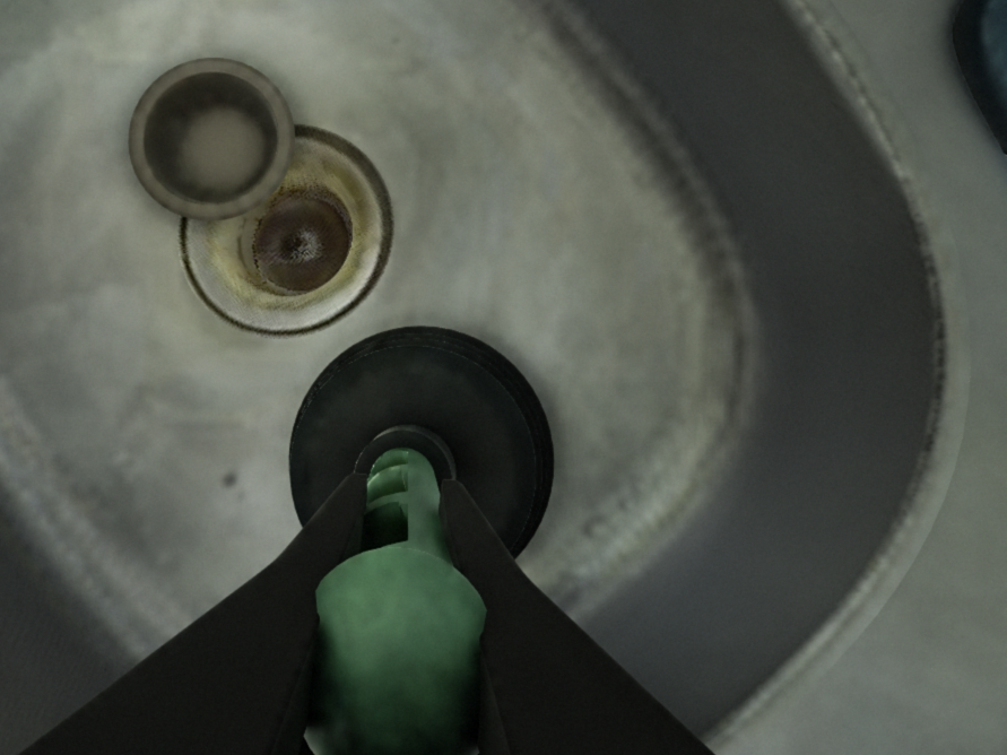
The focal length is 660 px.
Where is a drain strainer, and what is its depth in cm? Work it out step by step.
Position in the image: (244, 123)
Edges: (152, 198), (270, 80)
Apparent size = √((270 − 152)² + (198 − 80)²) = 167 px
Physical size ≈ 6.9 cm
Distance from the camera = focal length × physical size / apparent size = 660 × 6.9 / 167 = 27.3 cm
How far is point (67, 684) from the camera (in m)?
0.217
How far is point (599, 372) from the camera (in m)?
0.264
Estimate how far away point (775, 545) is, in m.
0.192
